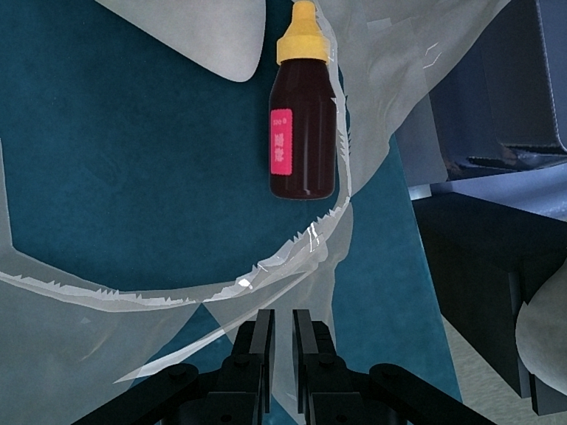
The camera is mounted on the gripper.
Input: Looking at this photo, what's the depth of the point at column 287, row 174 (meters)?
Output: 0.300
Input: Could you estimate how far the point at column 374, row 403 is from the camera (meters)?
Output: 0.108
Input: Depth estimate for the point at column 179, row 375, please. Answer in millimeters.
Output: 109
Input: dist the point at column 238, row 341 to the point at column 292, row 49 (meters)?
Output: 0.229
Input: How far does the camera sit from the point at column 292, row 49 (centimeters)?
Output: 29.0
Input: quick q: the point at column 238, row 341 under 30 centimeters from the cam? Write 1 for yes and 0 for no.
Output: 1
